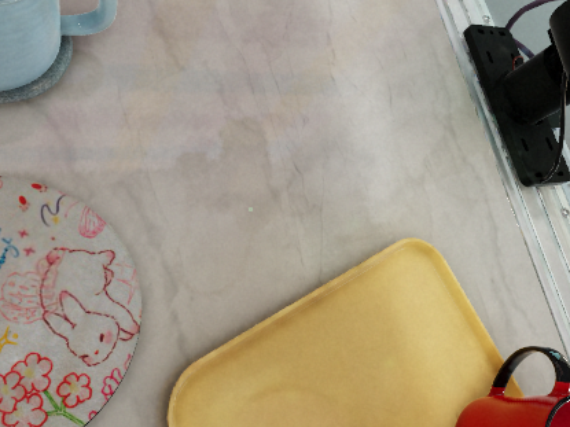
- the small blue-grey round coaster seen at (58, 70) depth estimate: 34.3cm.
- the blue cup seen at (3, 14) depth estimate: 26.0cm.
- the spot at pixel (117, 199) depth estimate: 34.0cm.
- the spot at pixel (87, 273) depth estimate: 31.5cm.
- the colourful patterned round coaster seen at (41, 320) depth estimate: 29.5cm.
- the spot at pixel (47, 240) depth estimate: 31.0cm.
